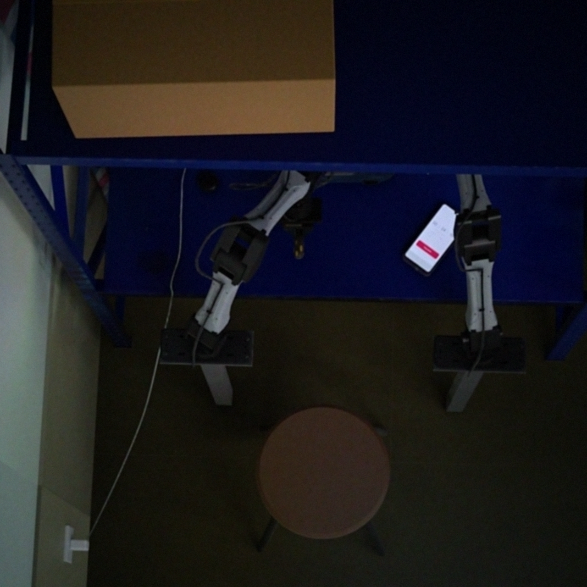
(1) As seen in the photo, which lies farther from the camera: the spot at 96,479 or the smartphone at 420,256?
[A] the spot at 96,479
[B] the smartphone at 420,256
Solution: A
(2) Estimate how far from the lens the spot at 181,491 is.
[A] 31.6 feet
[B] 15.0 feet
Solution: B
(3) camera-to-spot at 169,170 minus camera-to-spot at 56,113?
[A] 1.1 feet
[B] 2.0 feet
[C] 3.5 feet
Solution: C
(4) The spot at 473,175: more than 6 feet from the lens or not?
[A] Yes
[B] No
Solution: A
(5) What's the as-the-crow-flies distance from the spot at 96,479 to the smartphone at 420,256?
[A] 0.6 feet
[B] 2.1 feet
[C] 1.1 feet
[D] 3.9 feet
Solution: D
